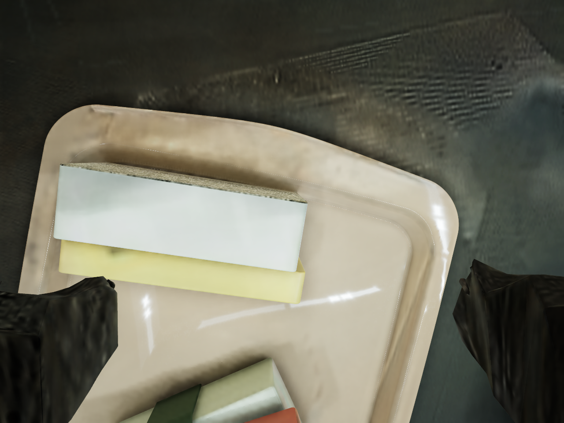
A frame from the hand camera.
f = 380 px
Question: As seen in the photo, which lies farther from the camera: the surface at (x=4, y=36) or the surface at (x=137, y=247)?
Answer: the surface at (x=4, y=36)

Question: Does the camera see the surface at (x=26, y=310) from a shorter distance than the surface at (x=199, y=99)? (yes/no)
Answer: yes

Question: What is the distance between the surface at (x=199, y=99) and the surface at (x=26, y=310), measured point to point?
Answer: around 10.8 centimeters

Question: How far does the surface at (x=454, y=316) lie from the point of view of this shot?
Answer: around 6.7 centimeters

